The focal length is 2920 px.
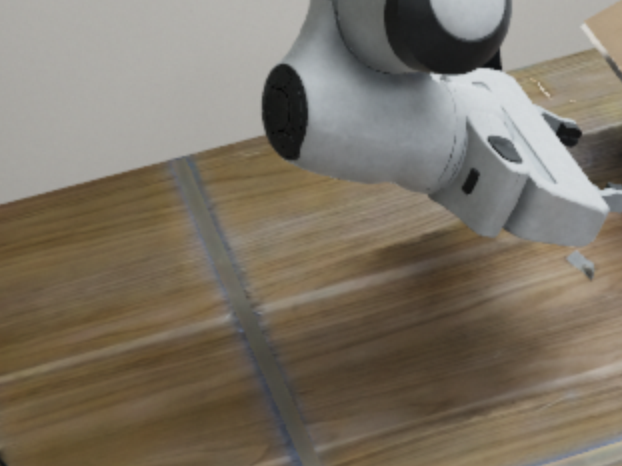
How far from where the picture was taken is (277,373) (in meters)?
2.312

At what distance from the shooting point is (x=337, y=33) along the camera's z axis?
7.154 feet

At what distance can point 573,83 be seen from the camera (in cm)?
254.4

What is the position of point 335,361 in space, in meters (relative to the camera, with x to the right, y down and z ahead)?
(0.019, 0.101, 2.314)

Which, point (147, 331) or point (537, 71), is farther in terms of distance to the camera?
point (537, 71)

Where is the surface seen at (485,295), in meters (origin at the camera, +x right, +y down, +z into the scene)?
(0.140, 0.050, 2.351)

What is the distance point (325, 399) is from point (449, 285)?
0.157m

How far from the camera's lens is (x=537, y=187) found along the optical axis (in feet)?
7.186

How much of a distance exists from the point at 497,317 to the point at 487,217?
15.7 centimetres

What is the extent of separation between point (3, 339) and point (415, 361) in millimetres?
342

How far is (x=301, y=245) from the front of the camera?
7.957 feet

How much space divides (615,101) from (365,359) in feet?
1.214

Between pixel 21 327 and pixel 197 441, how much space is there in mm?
212

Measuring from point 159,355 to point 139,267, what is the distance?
0.111 meters

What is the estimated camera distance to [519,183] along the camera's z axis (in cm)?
218.2

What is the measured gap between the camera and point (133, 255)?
2.442m

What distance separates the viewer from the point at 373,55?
2167mm

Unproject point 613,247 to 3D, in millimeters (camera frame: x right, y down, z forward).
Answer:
(246, 11, 2375)

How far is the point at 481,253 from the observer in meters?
2.390
